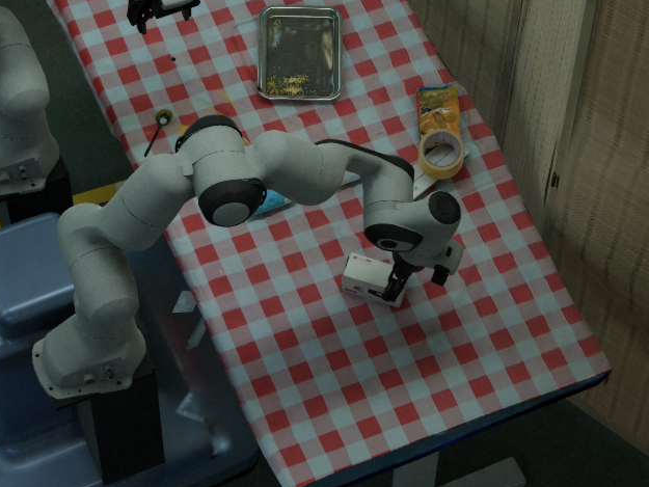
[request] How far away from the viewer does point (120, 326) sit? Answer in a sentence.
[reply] Measured from the camera, point (120, 326) is 4.28 meters away.
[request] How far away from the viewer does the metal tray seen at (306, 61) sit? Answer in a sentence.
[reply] Measured from the camera, the metal tray seen at (306, 61) is 4.82 meters away.
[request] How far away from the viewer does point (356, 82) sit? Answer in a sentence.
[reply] Measured from the camera, point (356, 82) is 4.80 meters away.
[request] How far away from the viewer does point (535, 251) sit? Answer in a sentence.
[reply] Measured from the camera, point (535, 251) is 4.59 meters away.
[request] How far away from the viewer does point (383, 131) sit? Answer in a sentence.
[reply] Measured from the camera, point (383, 131) is 4.74 meters away.
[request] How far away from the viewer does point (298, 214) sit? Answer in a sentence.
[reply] Measured from the camera, point (298, 214) is 4.62 meters away.
